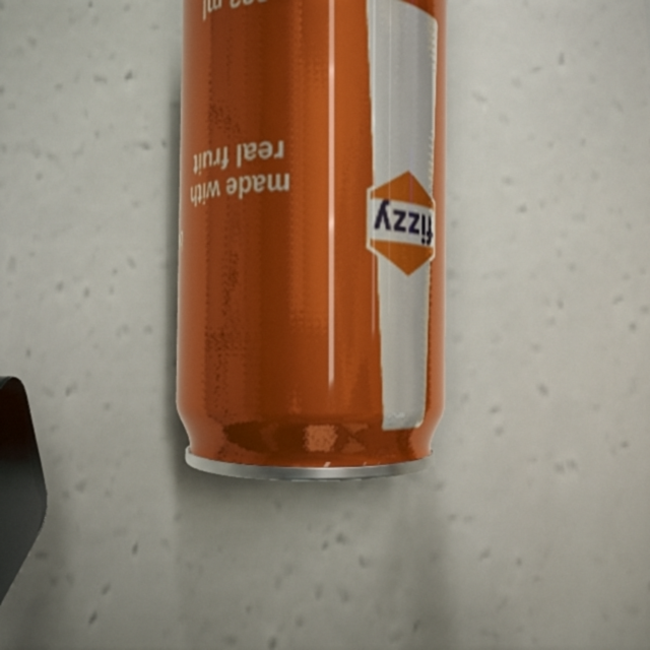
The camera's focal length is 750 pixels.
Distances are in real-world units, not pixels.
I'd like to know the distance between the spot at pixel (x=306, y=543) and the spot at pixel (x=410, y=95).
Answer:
11.3 centimetres.
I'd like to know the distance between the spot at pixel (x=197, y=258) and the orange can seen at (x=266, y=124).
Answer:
2.9 centimetres.
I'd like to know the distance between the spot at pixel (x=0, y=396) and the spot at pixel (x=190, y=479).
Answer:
10.7 centimetres.
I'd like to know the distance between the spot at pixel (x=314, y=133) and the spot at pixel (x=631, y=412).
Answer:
11.4 centimetres.
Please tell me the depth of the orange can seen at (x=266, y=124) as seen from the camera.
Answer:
13.6 centimetres.
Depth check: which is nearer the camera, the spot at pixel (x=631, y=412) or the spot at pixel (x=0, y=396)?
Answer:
The spot at pixel (x=0, y=396).
